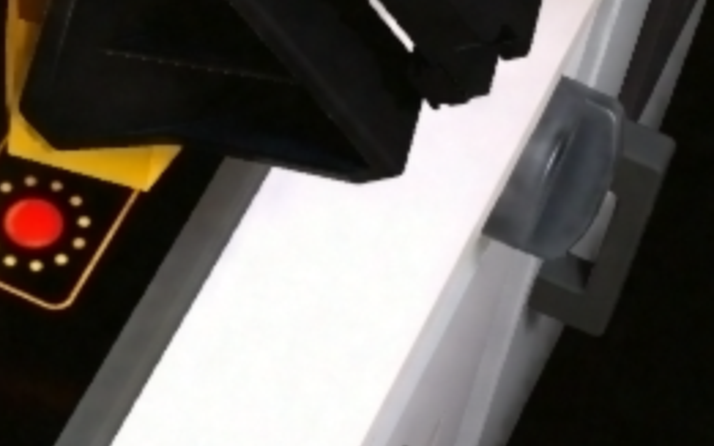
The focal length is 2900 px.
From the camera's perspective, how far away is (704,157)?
50.27 inches

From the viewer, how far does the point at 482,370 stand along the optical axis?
875 mm

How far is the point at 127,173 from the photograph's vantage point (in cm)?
50.9

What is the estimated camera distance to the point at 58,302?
1.778 ft

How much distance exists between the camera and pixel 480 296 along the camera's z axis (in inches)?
29.92

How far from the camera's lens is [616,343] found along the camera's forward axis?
1218 millimetres

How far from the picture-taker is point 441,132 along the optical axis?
579 millimetres

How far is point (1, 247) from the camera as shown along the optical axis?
21.54 inches

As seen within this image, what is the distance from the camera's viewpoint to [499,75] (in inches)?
23.16

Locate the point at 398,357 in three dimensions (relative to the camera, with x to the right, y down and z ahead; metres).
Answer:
(0.008, 0.025, 0.549)

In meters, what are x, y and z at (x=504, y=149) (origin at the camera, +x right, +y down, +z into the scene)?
(0.029, -0.015, 0.578)
